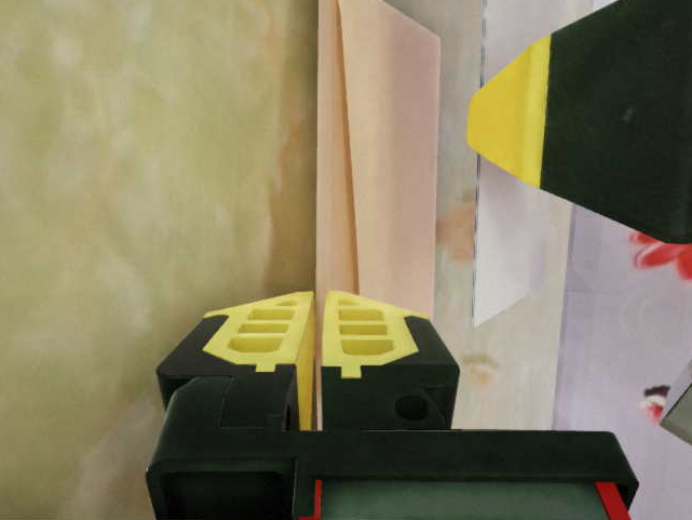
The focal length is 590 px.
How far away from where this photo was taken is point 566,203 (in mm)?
544

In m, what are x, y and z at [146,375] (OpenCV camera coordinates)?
(-0.053, 0.031, 0.156)

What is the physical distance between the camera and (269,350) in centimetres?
12.6

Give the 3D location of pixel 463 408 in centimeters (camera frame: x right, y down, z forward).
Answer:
(7.3, 9.1, 36.4)

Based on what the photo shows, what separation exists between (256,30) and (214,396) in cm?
12.6

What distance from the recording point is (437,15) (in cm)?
28.6

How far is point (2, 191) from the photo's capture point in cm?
12.2

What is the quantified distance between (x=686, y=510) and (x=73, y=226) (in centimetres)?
62.5

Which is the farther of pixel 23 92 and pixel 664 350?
pixel 664 350

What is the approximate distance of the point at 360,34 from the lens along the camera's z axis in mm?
206

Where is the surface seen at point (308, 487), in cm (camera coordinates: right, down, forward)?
(-0.5, 3.1, 7.9)

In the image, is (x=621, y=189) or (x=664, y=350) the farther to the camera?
(x=664, y=350)

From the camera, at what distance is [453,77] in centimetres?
30.8

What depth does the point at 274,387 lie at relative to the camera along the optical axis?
0.097 m

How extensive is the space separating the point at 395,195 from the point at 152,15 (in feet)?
0.392

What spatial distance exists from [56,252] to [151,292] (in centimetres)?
2.9

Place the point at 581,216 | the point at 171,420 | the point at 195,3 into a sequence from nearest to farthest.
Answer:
the point at 171,420 → the point at 195,3 → the point at 581,216

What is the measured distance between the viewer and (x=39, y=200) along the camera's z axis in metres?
0.129

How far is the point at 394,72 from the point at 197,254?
114mm

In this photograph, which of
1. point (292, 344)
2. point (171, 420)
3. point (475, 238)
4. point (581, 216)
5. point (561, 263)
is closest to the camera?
point (171, 420)

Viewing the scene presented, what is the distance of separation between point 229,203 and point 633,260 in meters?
0.509

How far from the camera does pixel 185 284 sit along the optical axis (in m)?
0.165

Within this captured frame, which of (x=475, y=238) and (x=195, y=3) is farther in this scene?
(x=475, y=238)
